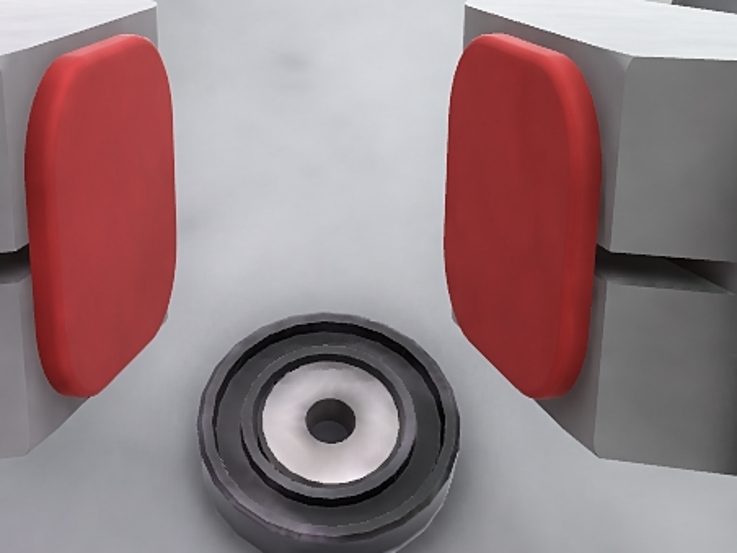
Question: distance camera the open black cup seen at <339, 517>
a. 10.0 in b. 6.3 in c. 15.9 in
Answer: b

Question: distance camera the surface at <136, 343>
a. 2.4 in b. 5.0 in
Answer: b

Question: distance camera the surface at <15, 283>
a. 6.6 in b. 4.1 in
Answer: b

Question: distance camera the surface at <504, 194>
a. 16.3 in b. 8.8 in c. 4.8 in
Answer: c

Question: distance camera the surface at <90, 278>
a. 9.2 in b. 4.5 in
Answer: b

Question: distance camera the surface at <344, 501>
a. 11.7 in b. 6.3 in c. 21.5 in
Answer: b

